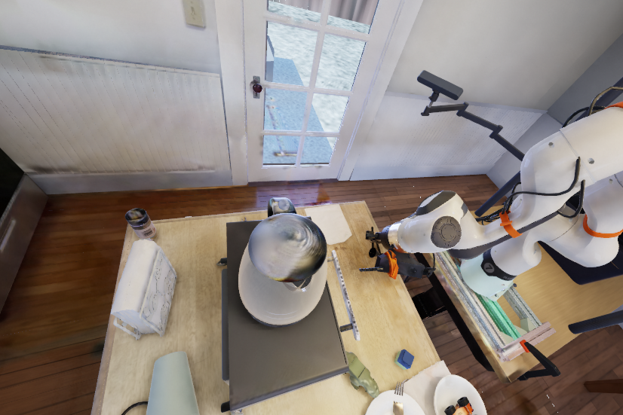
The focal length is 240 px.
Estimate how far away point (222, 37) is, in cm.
121.5
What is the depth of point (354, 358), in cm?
59.4
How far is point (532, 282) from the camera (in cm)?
104.5
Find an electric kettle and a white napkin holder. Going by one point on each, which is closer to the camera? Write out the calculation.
Electric kettle: at (287, 237), depth ≈ 34.6 cm
White napkin holder: at (151, 263), depth ≈ 51.3 cm
Depths: 34.6 < 51.3
Closer: electric kettle
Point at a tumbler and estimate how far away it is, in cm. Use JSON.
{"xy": [169, 369], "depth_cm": 48.9}
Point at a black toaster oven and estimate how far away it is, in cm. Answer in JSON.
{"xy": [262, 367], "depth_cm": 41.5}
